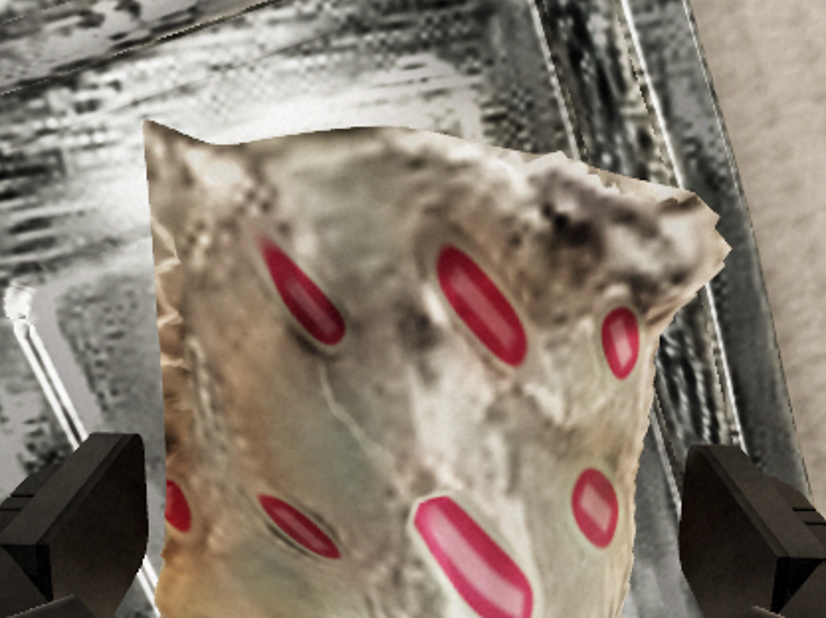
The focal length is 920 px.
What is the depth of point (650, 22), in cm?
16.0
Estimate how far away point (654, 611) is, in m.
0.210
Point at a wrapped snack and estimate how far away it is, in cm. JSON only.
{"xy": [371, 468], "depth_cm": 14.3}
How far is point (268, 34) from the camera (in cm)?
17.0
